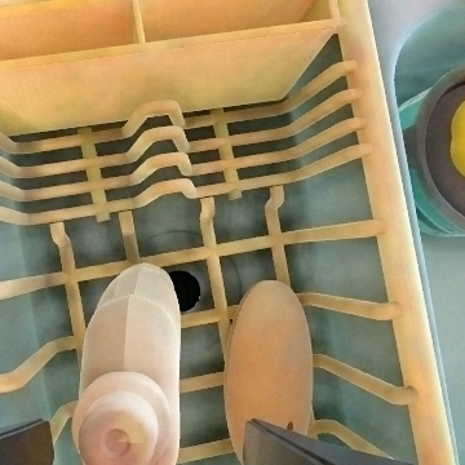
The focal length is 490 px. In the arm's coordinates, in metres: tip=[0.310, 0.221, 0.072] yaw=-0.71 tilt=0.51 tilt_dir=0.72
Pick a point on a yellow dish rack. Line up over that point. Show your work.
Yellow dish rack: pixel (204, 58)
Going straight down, the gripper lands at: (144, 360)
Gap right in the image ≈ 0.017 m
Gap up in the image ≈ 0.097 m
Image right, in the arm's axes = (cos(yaw), sin(yaw)) = (cos(-0.71), sin(-0.71)) = (0.758, -0.652)
Image up, in the arm's axes = (-sin(yaw), cos(yaw)) = (0.652, 0.758)
Move = gap right * image right + gap up * image up = 0.017 * (0.758, -0.652) + 0.097 * (0.652, 0.758) = (0.076, 0.062) m
New position = tip + move = (0.310, 0.221) + (0.076, 0.062) = (0.386, 0.283) m
Distance to move = sqrt(0.076^2 + 0.062^2) = 0.098 m
Lined up already (within 0.02 m)? 0.098 >= 0.02, so no
